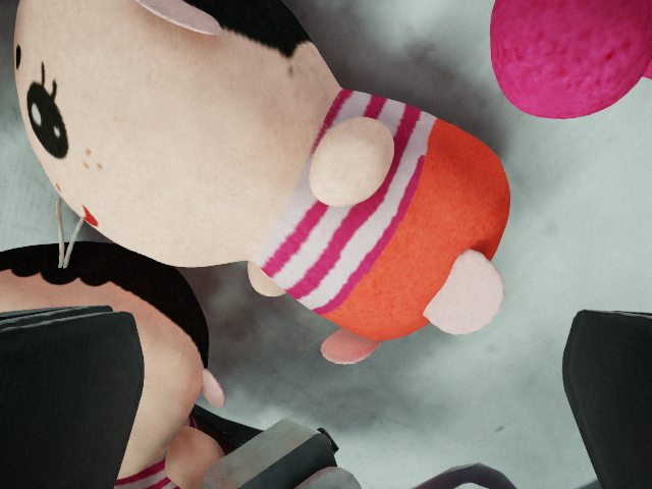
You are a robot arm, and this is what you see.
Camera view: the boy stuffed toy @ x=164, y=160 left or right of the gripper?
left
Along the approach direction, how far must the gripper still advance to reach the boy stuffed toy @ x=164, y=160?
9.4 centimetres
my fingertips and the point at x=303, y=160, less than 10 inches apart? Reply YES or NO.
YES
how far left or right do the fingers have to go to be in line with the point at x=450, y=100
right: 4.2 centimetres
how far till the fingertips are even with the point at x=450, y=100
15.4 centimetres
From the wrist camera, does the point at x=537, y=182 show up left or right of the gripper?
right
